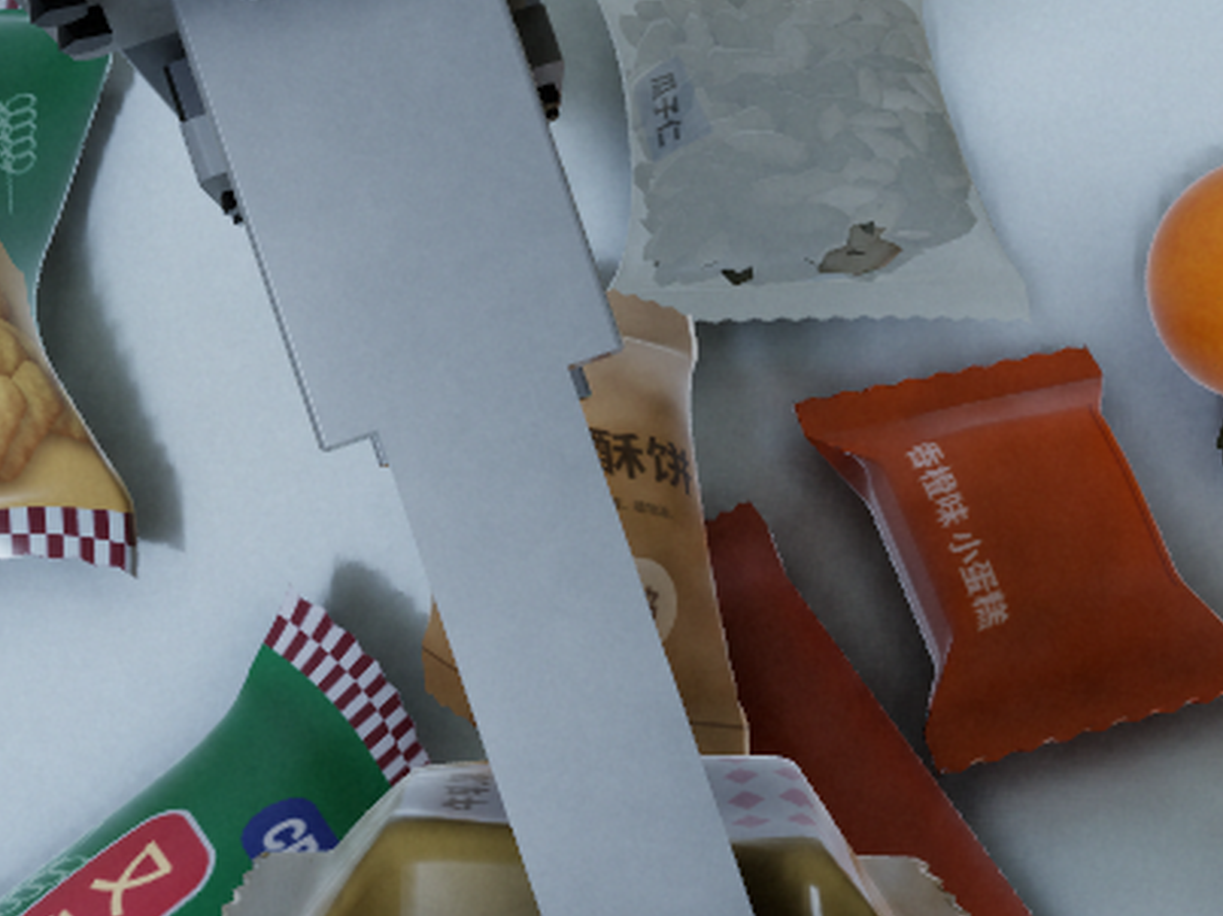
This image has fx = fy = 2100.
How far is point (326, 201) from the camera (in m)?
0.14
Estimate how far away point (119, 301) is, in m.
0.37
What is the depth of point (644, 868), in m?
0.14
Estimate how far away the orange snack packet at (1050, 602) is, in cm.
34.9
